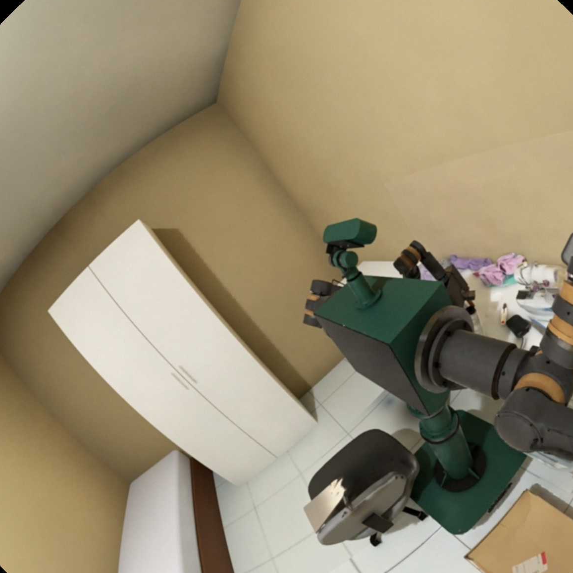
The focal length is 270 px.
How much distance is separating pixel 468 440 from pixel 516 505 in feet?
1.369

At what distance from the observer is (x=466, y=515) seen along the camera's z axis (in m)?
0.638

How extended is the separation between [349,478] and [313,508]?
34.0cm

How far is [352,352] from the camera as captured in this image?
26.21 inches

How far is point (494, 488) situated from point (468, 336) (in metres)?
0.935

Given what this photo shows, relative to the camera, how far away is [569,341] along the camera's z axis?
0.143 meters

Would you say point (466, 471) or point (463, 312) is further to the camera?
point (466, 471)

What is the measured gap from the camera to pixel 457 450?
71.0 cm

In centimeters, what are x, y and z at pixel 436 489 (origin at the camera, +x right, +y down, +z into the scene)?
(65.1, 87.8, 83.5)

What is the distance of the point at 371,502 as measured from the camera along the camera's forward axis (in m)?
0.689

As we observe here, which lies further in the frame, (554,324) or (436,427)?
(436,427)

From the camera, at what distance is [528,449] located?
0.202 metres

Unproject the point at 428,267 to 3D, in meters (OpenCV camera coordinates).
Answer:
(0.408, -0.057, 0.715)

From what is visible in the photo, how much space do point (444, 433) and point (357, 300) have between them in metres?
0.549

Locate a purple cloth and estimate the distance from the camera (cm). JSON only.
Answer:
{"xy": [471, 263], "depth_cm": 106.8}

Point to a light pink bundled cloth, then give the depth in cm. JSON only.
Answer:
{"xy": [489, 277], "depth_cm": 90.1}

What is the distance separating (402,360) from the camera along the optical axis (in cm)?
44.3

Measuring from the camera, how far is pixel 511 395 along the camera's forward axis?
0.810 ft

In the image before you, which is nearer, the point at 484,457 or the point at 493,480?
the point at 493,480
